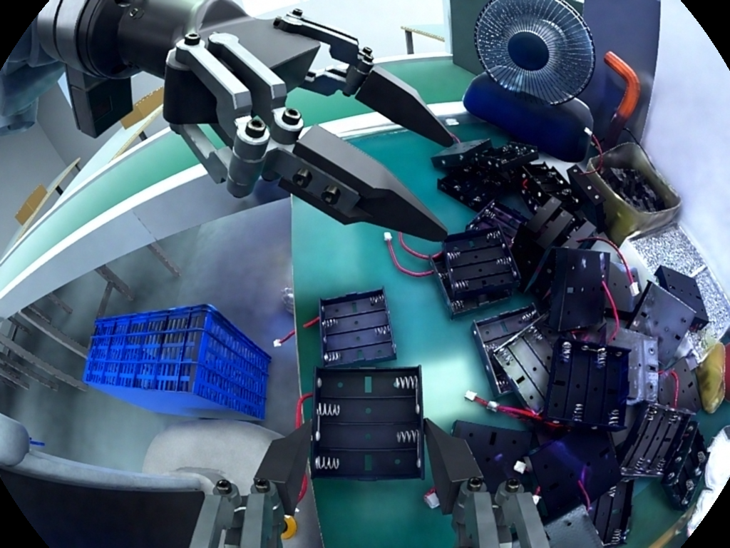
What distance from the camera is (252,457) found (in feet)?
1.84

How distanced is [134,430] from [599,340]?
155.7 cm

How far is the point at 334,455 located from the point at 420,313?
0.462 feet

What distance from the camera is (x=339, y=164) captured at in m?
0.08

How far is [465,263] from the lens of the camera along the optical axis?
0.25m

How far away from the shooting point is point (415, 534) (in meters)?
0.14

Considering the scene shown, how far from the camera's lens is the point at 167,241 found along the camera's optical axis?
1576 mm

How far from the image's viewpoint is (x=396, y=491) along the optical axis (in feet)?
0.53

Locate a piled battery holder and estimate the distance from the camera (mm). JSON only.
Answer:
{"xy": [578, 241], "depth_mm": 183}

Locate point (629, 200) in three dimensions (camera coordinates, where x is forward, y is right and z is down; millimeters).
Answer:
(248, 335, -94)

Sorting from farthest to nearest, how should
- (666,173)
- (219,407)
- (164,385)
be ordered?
(219,407), (164,385), (666,173)

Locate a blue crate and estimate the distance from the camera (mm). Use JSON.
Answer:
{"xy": [138, 397], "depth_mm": 670}

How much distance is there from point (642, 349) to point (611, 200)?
0.565 feet

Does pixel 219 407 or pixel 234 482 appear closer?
pixel 234 482

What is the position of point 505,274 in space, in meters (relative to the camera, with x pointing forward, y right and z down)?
(0.232, 0.122, 0.000)

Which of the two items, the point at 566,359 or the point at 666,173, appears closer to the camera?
the point at 566,359

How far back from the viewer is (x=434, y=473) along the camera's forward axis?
102 mm

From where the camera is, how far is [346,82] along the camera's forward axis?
13.3cm

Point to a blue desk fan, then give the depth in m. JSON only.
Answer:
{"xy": [529, 66], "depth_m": 0.268}

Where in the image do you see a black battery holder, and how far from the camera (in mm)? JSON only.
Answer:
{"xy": [333, 439], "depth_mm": 142}

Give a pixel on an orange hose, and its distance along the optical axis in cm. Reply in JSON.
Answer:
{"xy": [617, 128], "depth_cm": 26.3}

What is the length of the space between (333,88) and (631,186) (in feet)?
1.28
